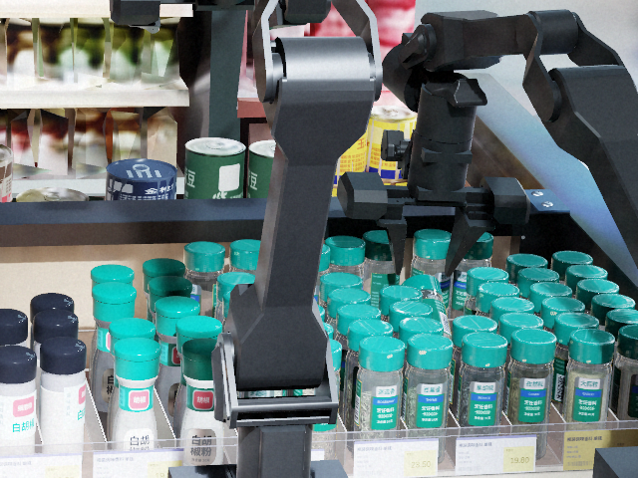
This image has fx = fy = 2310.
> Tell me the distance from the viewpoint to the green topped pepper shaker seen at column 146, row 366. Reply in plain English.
Depth: 2.02 metres.
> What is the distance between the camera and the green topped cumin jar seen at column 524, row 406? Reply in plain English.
The camera is 2.11 metres from the green topped cumin jar seen at column 524, row 406.
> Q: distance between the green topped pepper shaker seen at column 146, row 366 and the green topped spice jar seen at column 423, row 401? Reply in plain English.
The distance is about 0.25 metres.
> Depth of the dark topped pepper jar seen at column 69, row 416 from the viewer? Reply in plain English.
2.03 metres from the camera.
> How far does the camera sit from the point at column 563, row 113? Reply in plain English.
Somewhere near 1.98 metres.
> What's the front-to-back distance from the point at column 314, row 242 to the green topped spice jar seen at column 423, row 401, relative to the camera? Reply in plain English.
The green topped spice jar seen at column 423, row 401 is farther by 0.39 metres.
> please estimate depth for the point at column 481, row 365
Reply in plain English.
Its depth is about 2.08 metres.
